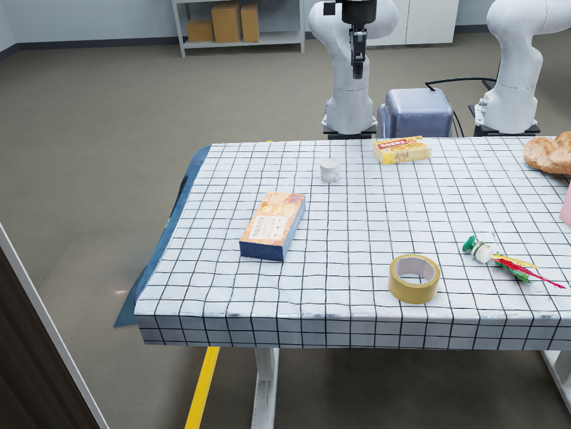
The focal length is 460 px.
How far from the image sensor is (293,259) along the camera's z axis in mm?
1002

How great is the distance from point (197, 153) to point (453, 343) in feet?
2.995

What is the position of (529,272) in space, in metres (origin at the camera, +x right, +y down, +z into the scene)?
(0.476, 0.113, 0.891)

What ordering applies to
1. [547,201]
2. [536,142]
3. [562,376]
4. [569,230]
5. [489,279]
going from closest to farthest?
1. [489,279]
2. [569,230]
3. [547,201]
4. [536,142]
5. [562,376]

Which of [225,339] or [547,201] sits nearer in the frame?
[225,339]

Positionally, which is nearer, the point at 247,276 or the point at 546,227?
the point at 247,276

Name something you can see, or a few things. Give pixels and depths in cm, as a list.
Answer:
- yellow snack box (386, 156): 129.0 cm
- teddy bear (557, 161): 108.5 cm
- yellow tape roll (421, 266): 92.5 cm

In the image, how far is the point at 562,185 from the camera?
3.860 ft

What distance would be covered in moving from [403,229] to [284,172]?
39.4 centimetres

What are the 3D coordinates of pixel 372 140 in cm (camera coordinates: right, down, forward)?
(27.3, -23.1, 142.8)

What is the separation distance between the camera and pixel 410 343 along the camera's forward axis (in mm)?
903

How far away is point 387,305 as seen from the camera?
2.891ft

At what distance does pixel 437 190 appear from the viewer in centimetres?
118.7

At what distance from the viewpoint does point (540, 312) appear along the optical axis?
849 millimetres

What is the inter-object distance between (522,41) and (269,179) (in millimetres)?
797

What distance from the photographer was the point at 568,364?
1457 mm

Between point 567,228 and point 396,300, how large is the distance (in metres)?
0.471

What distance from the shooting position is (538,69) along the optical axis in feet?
4.338
